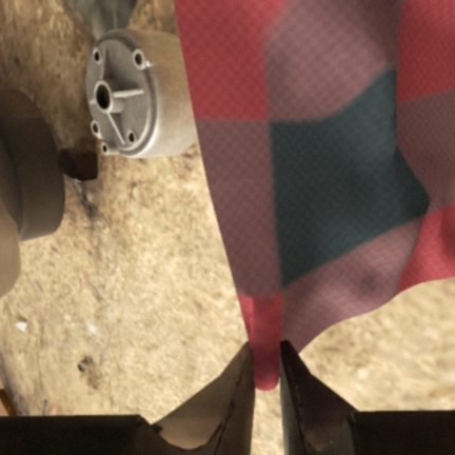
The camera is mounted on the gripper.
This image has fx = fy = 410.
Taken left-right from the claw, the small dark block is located 0.200 m left.
